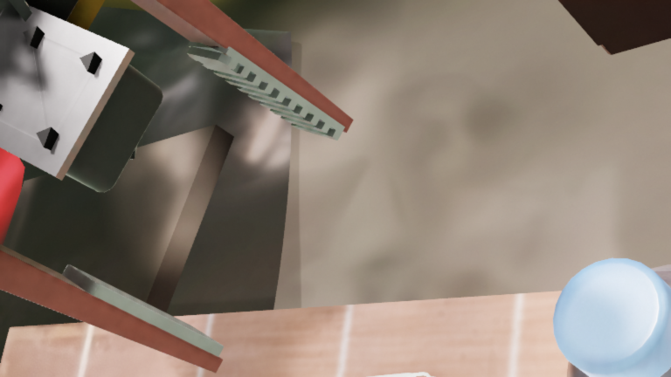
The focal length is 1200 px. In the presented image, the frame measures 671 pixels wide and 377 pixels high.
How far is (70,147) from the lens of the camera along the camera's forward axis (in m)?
0.22

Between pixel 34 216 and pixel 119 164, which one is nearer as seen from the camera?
pixel 119 164

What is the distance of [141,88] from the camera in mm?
229

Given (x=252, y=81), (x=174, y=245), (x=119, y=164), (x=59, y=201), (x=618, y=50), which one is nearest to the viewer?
(x=119, y=164)

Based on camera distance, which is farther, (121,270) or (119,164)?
(121,270)

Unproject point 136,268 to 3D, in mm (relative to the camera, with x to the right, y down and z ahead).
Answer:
(-203, 82, 1225)

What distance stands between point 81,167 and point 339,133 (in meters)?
0.10

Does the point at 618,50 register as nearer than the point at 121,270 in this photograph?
Yes

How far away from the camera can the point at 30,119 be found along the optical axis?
0.22m

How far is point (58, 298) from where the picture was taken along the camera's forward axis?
271 mm

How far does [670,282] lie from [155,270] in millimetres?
901

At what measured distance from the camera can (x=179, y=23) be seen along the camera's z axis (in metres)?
0.28

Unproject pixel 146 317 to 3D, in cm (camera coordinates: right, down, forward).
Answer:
(-4.5, 3.1, 28.6)

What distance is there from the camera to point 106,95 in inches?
8.64

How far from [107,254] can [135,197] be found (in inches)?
2.64

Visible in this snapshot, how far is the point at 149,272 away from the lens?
121.0 centimetres

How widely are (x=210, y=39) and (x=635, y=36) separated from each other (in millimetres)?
312

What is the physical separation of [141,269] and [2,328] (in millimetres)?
207

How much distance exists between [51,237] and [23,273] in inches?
43.14

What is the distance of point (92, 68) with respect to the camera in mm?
220

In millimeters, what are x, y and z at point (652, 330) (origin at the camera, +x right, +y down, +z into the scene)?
(84, 38, 317)

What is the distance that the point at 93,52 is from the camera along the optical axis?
0.722 ft

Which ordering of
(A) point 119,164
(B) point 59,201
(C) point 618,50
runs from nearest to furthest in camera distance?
(A) point 119,164, (C) point 618,50, (B) point 59,201
